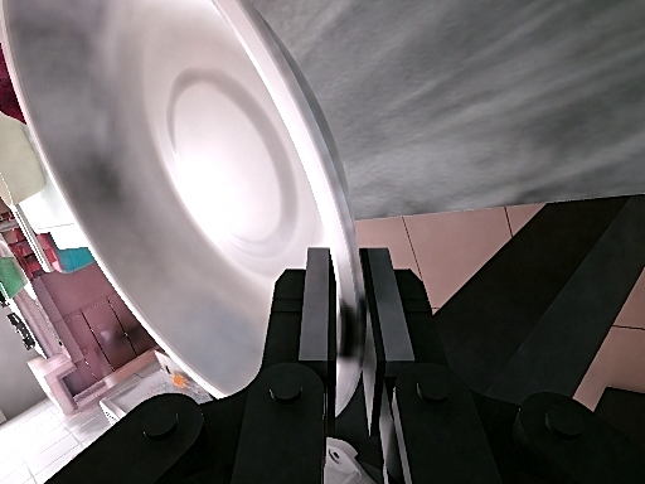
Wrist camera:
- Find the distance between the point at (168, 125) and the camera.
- 0.175 metres
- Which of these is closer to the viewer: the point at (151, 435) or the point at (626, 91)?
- the point at (151, 435)
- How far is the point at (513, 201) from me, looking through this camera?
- 0.222 metres
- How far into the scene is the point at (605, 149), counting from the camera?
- 0.186 metres
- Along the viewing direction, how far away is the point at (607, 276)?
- 0.702 metres
